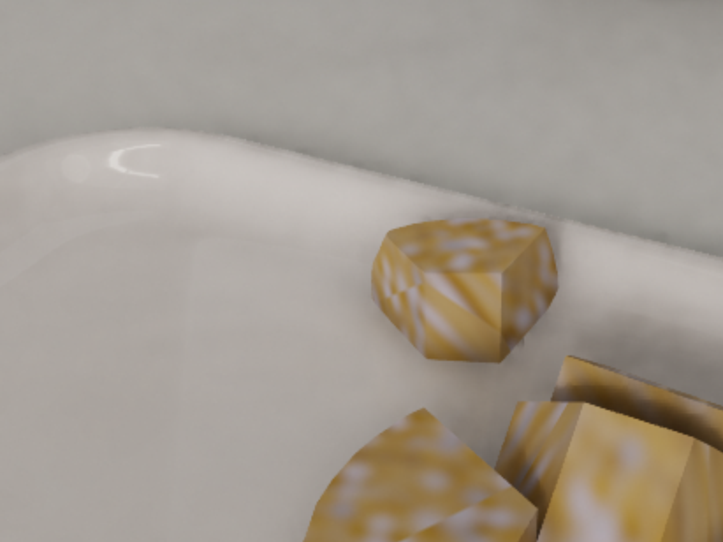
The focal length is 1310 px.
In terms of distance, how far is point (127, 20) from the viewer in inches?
12.06

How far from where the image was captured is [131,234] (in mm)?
220

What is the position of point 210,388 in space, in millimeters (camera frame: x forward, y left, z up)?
(185, 21, -17)

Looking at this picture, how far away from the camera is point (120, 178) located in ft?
0.747

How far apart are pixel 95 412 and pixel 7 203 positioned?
5.3 centimetres

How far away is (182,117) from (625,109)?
3.55 inches

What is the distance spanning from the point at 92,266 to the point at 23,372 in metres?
0.029

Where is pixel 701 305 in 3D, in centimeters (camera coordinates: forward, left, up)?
(19.7, -5.1, -0.5)

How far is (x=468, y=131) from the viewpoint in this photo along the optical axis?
26.2 centimetres

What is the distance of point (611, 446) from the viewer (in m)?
0.132

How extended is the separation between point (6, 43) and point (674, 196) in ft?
0.492

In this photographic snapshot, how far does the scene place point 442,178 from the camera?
9.66 inches

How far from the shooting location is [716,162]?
0.253 meters

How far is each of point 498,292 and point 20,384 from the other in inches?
2.71

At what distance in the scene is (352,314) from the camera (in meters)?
0.201

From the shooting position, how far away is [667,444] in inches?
5.17

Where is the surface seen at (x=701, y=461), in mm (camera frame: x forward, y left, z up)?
(132, -34, -19)
